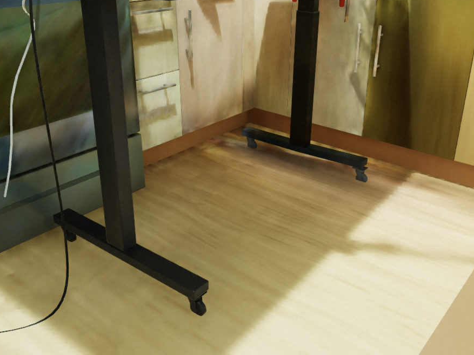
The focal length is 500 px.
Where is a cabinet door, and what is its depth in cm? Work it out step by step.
Location: (418, 20)
Endpoints: (370, 58), (469, 76)
Size in pixels = sqrt((469 - 370)^2 + (76 - 58)^2) = 101 px
Physical size ≈ 39.5 cm
Distance from the camera = focal length * physical size / size in pixels = 500 * 39.5 / 101 = 195.5 cm
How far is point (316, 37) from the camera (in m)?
2.018
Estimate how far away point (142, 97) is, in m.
1.975
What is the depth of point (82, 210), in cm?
174.5
